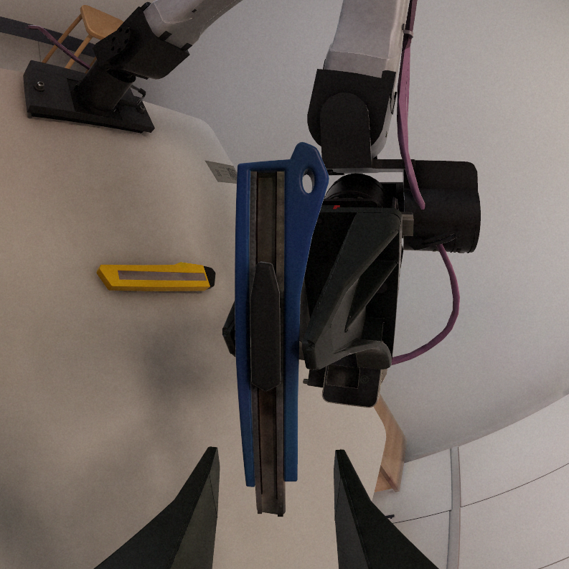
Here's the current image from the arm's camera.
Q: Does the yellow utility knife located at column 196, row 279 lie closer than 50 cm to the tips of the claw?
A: Yes.
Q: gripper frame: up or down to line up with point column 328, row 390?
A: Down.
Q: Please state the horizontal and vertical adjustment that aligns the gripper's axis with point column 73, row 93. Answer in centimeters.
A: Left: 27.1 cm, up: 27.0 cm.
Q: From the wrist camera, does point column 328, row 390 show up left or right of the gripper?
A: Right.
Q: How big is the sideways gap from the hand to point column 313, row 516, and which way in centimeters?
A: Right: 3.7 cm.
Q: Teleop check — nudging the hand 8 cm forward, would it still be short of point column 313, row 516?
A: Yes.
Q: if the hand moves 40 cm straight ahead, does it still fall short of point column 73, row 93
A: No.
